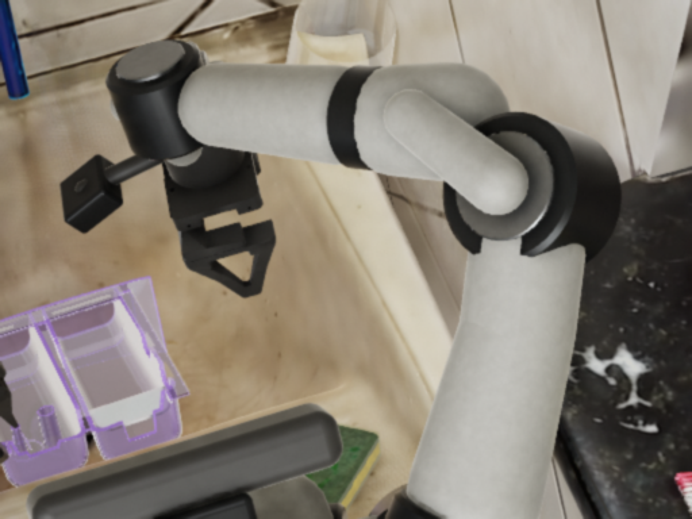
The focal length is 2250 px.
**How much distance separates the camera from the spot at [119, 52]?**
194 cm

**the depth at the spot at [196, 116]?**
142 cm

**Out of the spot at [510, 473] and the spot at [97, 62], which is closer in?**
the spot at [510, 473]

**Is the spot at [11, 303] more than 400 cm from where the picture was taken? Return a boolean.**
false

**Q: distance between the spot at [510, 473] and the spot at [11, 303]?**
91 cm

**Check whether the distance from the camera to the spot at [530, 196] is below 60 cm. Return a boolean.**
false

